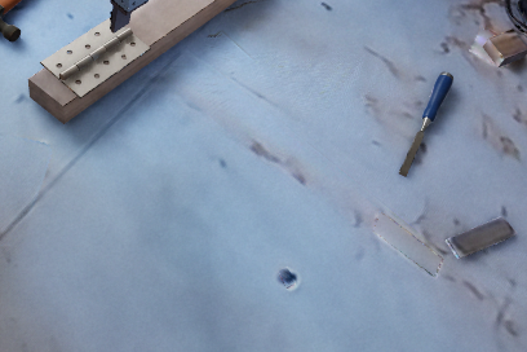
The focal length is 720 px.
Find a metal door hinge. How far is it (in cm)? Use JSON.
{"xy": [96, 57], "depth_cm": 98.0}
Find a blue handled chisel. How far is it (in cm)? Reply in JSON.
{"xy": [434, 100], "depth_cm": 115.5}
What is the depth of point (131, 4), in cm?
83.0
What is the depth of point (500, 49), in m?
1.259
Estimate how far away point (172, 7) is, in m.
1.078
